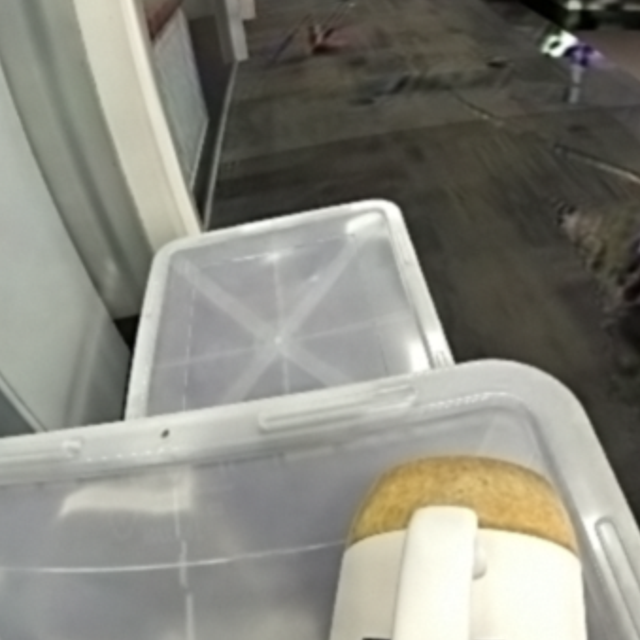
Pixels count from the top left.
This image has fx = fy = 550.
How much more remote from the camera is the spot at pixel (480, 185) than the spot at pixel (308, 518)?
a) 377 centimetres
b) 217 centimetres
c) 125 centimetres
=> c) 125 centimetres
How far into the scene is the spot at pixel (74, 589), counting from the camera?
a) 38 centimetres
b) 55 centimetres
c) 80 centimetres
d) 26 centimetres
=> d) 26 centimetres
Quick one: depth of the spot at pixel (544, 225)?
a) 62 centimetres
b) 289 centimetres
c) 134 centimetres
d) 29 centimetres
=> c) 134 centimetres
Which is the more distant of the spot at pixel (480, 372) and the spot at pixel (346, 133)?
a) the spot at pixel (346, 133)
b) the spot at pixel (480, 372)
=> a) the spot at pixel (346, 133)
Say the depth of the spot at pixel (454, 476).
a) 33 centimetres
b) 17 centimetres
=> b) 17 centimetres
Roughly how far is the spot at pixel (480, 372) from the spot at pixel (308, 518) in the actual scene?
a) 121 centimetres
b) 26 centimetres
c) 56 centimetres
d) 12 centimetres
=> d) 12 centimetres
